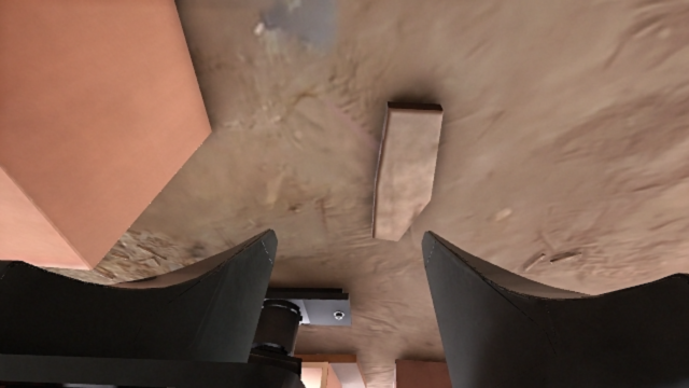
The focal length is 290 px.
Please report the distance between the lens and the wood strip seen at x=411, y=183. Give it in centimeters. 27.5 cm
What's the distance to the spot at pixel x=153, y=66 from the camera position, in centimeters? 18.7 cm
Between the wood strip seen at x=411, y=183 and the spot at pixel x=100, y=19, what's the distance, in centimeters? 23.9 cm
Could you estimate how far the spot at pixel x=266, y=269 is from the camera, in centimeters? 13.8 cm
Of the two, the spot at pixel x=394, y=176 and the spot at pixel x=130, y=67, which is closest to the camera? The spot at pixel x=130, y=67
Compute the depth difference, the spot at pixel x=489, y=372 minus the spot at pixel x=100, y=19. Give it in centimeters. -6.5 cm
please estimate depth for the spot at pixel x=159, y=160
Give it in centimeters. 19.9 cm
